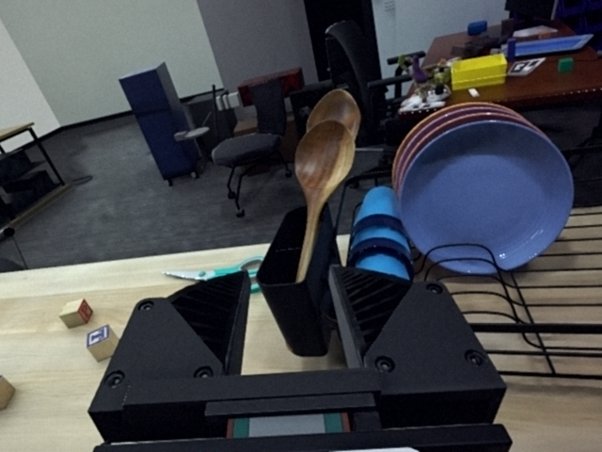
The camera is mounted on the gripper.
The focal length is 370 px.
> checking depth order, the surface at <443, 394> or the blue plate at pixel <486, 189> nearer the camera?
the surface at <443, 394>
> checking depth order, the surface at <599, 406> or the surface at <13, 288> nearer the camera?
the surface at <599, 406>
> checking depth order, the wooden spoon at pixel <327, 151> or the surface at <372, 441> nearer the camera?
the surface at <372, 441>
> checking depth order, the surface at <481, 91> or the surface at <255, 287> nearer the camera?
the surface at <255, 287>
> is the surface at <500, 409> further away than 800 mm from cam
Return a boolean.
false
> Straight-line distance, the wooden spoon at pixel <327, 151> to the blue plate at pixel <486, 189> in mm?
approximately 193 mm
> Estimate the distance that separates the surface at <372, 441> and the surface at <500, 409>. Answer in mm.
approximately 307 mm
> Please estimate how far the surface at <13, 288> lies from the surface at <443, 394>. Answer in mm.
approximately 844 mm
